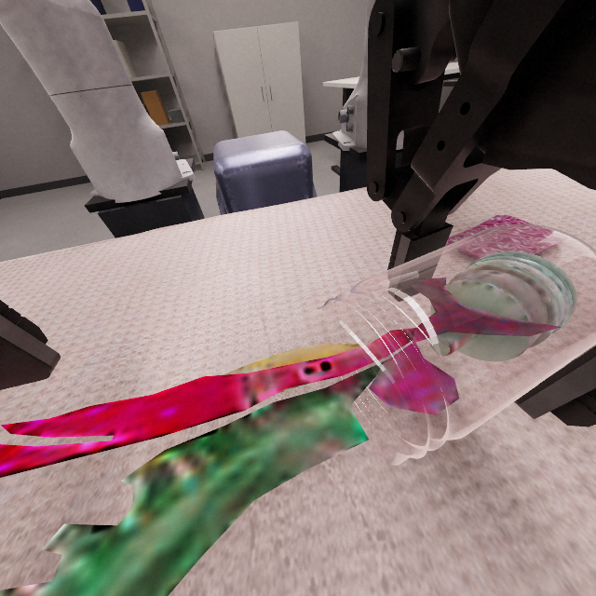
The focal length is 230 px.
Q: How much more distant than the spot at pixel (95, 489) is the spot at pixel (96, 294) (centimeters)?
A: around 11.4 centimeters
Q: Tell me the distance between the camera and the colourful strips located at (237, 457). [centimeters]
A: around 6.1 centimeters
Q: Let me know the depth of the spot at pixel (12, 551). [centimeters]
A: around 10.4 centimeters
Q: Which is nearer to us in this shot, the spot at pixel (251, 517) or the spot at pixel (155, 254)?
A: the spot at pixel (251, 517)
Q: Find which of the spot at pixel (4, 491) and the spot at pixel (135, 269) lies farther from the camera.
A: the spot at pixel (135, 269)
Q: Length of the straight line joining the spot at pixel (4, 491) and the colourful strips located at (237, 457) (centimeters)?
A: around 16.2 centimeters
